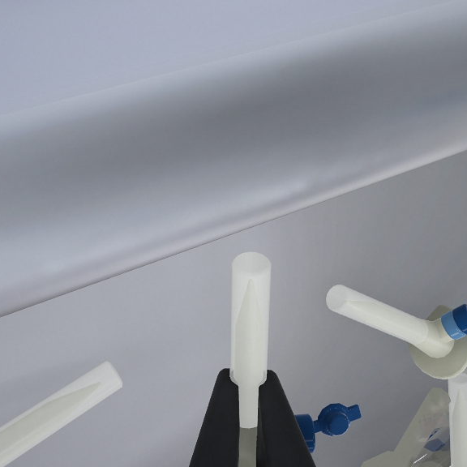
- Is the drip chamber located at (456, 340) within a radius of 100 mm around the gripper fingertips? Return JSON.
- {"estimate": true}
